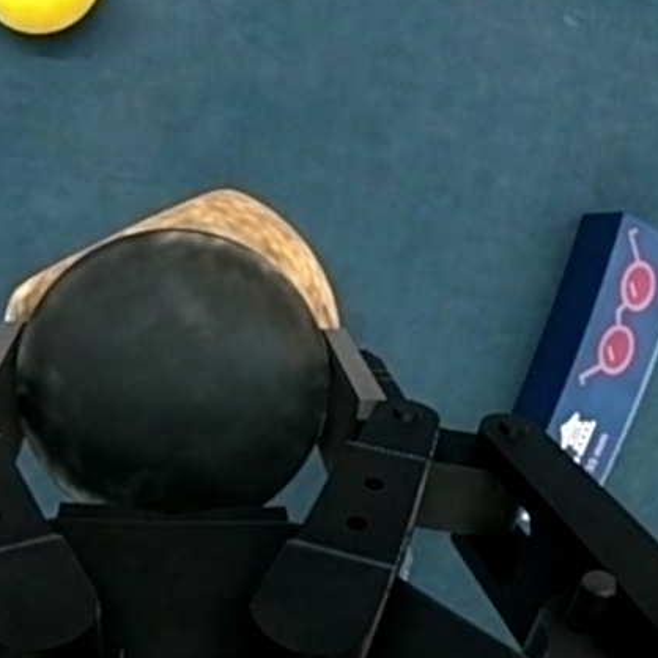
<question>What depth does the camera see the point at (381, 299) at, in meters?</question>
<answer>It's roughly 0.301 m from the lens.</answer>
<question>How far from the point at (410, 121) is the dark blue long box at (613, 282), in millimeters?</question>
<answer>115 mm or so.</answer>
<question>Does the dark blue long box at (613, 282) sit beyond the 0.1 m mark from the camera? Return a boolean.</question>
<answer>True</answer>
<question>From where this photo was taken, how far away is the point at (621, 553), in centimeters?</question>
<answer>Close to 8.6 cm.</answer>
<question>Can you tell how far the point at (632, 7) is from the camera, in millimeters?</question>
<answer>Around 316 mm.</answer>
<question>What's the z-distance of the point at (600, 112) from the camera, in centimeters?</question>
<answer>It's 31.7 cm away.</answer>
